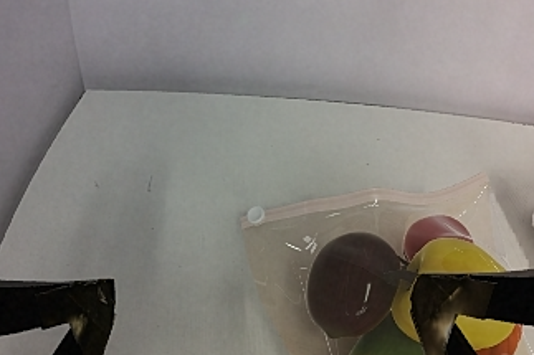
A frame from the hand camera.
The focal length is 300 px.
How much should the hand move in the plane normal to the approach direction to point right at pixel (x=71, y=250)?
It's 17.6 cm to the left and 6.2 cm down.
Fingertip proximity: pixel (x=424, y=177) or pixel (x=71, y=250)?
Pixel (x=71, y=250) is closer.
